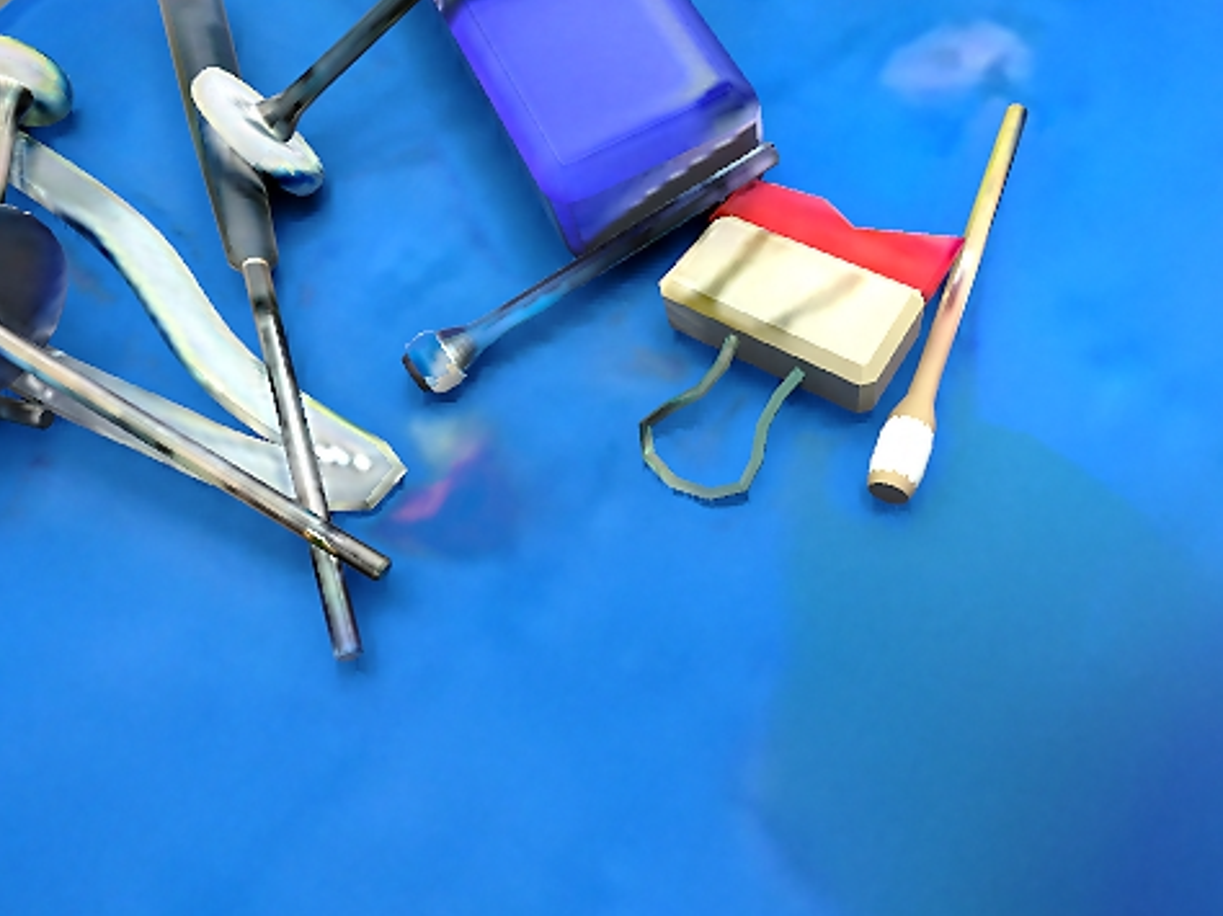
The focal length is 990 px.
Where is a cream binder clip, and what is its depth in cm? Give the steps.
Position in the image: (790, 290)
Edges: (693, 495), (838, 214)
Size in pixels = √((838 − 693)² + (495 − 214)²) = 316 px
Physical size ≈ 3.1 cm
Depth = focal length × physical size ÷ size in pixels = 990 × 3.1 ÷ 316 = 9.7 cm
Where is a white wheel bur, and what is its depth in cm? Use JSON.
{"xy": [254, 135], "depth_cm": 9.2}
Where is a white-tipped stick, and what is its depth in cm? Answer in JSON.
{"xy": [896, 476], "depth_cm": 8.5}
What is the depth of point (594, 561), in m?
0.088
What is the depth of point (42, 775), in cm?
8.3
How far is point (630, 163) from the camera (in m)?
0.089
